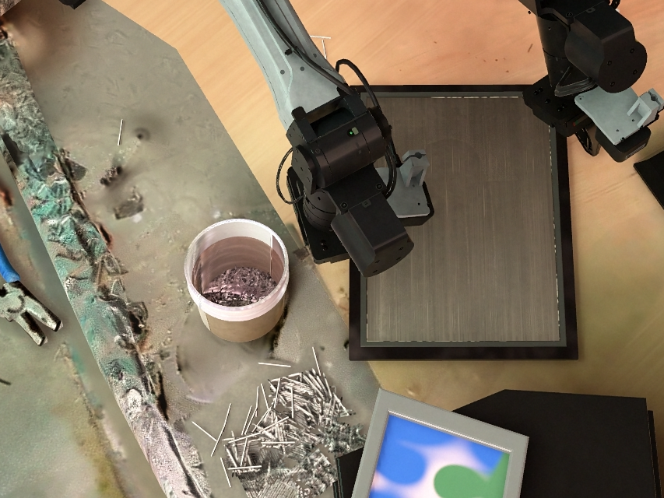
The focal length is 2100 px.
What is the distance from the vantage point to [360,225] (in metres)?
1.93

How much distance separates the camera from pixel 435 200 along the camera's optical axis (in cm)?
217.0

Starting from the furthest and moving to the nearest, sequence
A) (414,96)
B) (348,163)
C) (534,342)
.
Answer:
(414,96) > (534,342) > (348,163)

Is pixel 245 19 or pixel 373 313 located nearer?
pixel 245 19

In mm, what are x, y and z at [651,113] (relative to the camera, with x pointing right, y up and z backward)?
(313, 133, -2063)

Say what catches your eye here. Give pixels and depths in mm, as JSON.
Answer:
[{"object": "round open tub", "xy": [264, 314], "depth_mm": 2062}, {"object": "blue handled pliers", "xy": [12, 299], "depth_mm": 2147}]

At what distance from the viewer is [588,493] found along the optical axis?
193.8 cm

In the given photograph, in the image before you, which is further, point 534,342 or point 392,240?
point 534,342

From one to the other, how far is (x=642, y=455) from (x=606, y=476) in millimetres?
41

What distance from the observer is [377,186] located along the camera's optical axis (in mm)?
1941

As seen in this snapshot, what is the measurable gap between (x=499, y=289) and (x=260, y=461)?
0.30 m

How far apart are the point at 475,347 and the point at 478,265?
0.09m

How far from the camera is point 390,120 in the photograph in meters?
2.22

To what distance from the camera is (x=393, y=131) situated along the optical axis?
2.21m

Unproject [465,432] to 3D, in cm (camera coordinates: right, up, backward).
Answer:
(12.4, -17.0, -194.9)

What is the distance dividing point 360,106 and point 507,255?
0.31 m

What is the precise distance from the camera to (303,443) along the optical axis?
6.735ft

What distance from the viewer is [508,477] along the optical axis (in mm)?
1927
